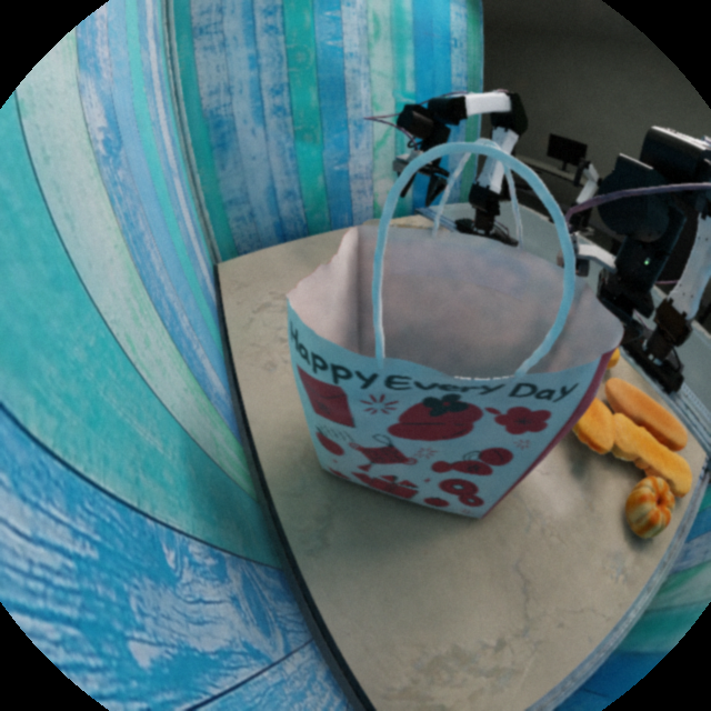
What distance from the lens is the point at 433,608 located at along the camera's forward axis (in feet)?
0.749

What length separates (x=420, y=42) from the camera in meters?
0.559

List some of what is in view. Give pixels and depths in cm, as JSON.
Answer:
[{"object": "round ribbed bread", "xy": [647, 500], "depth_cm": 22.4}]

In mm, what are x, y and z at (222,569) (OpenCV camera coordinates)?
(-90, 144, 151)

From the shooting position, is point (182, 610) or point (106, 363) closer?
point (182, 610)

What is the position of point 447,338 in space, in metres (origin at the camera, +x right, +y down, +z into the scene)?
(0.100, -0.019, 0.314)

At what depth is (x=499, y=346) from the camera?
282mm

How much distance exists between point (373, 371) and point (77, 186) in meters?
0.208

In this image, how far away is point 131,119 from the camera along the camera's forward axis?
0.188 m

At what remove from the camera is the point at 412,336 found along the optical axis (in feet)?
1.073

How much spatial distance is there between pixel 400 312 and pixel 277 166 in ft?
2.333

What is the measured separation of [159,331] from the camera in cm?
21.9

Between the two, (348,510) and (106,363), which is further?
(348,510)

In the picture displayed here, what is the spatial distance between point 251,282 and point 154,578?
678 mm

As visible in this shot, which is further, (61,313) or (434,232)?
(434,232)

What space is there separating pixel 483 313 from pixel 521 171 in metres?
0.225

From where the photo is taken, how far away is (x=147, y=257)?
0.224 metres

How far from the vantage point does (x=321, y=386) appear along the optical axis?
0.586ft
